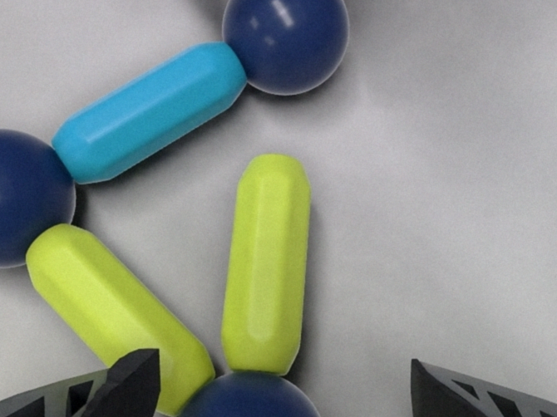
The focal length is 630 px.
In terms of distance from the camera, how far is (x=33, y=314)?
166 mm

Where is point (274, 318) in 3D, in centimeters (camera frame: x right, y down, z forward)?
(-0.1, 2.4, 14.0)

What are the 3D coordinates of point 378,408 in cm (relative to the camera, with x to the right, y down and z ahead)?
(2.5, 5.0, 15.9)

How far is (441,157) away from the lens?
0.181 meters

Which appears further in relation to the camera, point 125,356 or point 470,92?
point 470,92

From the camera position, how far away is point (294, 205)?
15.0 centimetres

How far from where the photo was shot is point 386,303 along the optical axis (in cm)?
16.8

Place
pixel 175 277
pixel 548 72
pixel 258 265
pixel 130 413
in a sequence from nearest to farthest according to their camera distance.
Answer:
pixel 130 413 → pixel 258 265 → pixel 175 277 → pixel 548 72

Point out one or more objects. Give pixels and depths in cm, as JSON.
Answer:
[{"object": "yellow-green stick", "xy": [281, 238], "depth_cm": 14.6}, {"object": "light blue stick", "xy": [174, 95], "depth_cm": 15.8}, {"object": "dark blue ball", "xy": [269, 22], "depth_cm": 15.7}]

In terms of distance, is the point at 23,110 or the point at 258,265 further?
the point at 23,110

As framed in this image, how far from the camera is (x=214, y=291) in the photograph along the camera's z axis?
16.8 centimetres

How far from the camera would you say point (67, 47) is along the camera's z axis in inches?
7.54

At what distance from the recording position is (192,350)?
140 millimetres

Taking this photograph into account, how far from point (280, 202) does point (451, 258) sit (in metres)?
0.054

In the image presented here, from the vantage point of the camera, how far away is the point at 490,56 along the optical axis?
0.192 m

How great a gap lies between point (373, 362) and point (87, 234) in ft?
0.257

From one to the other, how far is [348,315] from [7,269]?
92mm

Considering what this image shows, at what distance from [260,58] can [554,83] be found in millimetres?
91
